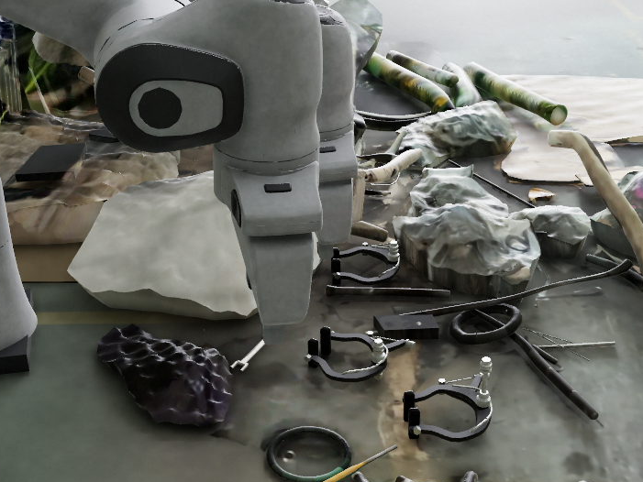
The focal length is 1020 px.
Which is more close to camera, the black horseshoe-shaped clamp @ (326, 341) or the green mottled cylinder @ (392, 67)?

the black horseshoe-shaped clamp

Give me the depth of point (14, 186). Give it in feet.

about 5.4 feet

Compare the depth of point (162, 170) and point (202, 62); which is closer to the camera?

point (202, 62)

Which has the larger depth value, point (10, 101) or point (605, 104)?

point (605, 104)

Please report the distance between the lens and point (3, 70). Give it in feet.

about 6.0 feet

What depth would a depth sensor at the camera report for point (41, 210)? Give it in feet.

about 5.2 feet

